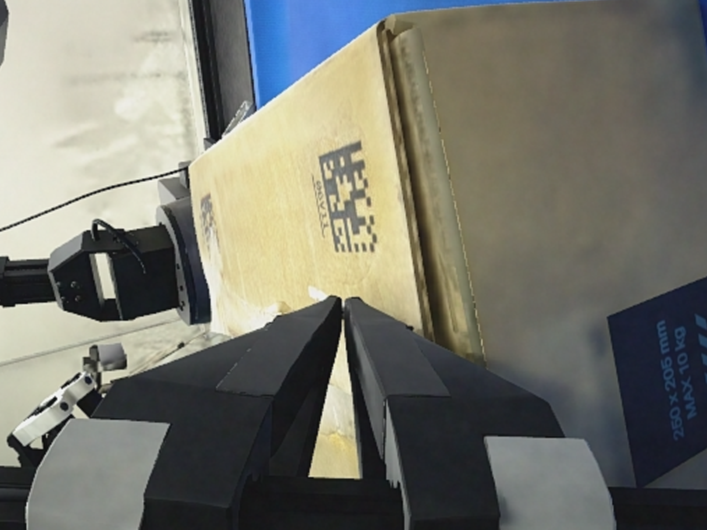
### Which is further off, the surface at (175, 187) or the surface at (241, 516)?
Farther: the surface at (175, 187)

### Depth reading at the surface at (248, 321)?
I'd say 29.4 cm.

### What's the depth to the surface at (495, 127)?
The camera is 14.6 cm from the surface at (495, 127).

